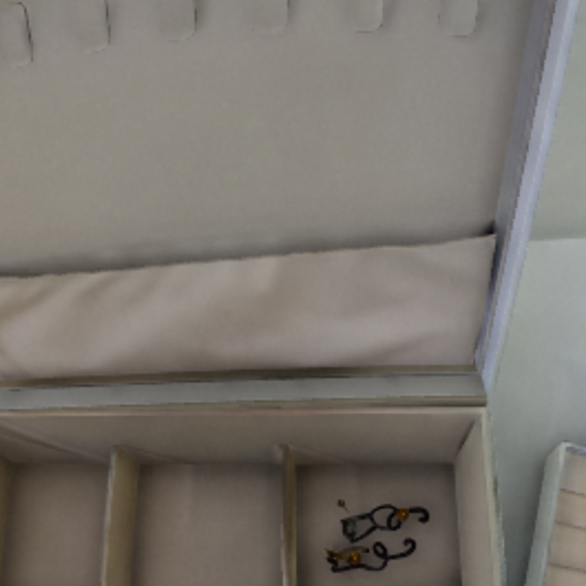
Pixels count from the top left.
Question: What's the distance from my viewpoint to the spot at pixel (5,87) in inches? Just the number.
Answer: 6.8

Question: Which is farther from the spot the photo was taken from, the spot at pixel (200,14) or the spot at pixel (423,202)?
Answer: spot at pixel (423,202)

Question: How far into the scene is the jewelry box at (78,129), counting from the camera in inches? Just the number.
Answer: 7.1

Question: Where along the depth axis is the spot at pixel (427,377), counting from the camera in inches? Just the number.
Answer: 8.5

